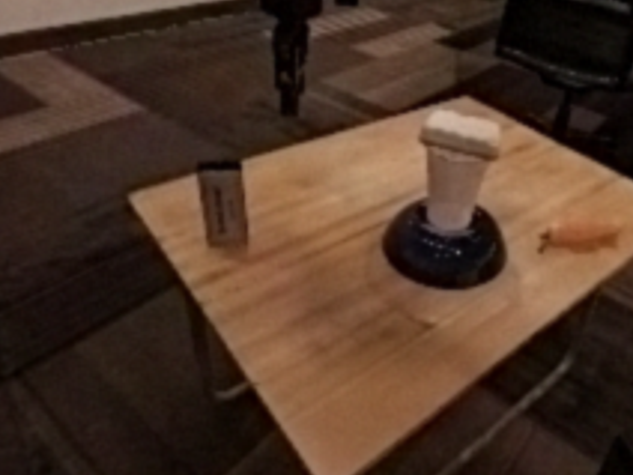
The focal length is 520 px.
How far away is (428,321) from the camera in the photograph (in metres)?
0.70

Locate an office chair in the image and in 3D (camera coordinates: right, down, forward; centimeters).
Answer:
(568, 19), at (74.8, -64.7, 135.6)

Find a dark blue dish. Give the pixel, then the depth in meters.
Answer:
(479, 252), 0.734 meters

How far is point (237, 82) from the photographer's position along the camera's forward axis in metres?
2.56

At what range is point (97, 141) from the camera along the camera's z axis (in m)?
2.12

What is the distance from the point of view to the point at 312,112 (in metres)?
2.31

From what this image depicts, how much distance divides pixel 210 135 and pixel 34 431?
1212 millimetres

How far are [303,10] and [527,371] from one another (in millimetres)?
1020

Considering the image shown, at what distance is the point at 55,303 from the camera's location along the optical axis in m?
1.49

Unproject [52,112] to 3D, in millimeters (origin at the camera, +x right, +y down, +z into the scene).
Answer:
(-1001, -529, 2307)

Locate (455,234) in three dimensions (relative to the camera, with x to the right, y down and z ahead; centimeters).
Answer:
(21.1, -0.8, 74.9)

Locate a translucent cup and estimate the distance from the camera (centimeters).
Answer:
(452,168), 67.3 centimeters

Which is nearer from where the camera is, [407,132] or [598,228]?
[598,228]

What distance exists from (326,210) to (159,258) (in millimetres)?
835

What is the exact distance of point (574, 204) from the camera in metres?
0.89

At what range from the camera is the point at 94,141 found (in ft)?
6.95

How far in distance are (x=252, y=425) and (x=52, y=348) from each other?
20.22 inches

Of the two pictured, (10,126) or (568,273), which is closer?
(568,273)

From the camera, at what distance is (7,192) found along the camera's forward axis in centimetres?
187.2

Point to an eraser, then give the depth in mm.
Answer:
[231, 219], 802 mm

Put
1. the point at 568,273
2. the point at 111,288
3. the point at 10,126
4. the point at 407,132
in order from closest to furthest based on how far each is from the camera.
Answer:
the point at 568,273, the point at 407,132, the point at 111,288, the point at 10,126
